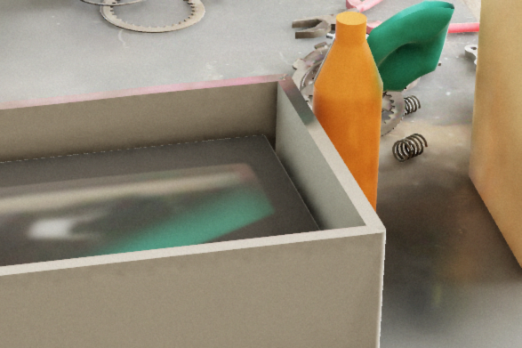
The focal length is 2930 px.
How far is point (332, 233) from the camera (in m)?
2.428
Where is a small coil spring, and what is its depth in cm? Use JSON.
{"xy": [410, 145], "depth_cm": 286.5}
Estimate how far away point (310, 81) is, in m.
2.976
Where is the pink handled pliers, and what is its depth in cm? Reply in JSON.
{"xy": [325, 23], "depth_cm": 309.8}
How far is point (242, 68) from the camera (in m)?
3.026
